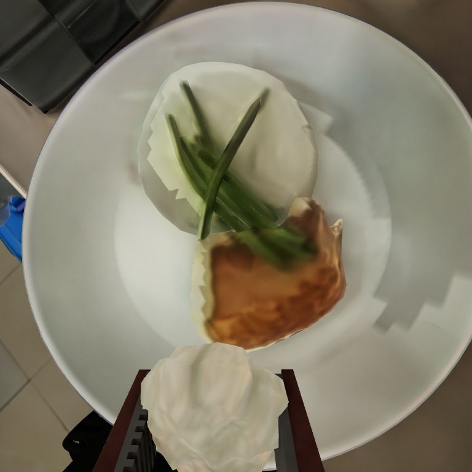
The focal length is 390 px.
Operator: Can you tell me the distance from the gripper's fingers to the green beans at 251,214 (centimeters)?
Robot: About 10.1 centimeters straight-line.
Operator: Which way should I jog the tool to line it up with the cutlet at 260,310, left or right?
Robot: Right for the cutlet at 260,310.
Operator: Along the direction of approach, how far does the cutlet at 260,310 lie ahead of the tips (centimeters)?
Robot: Still 7.1 centimeters.
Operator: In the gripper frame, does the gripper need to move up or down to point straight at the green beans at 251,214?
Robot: Move up.
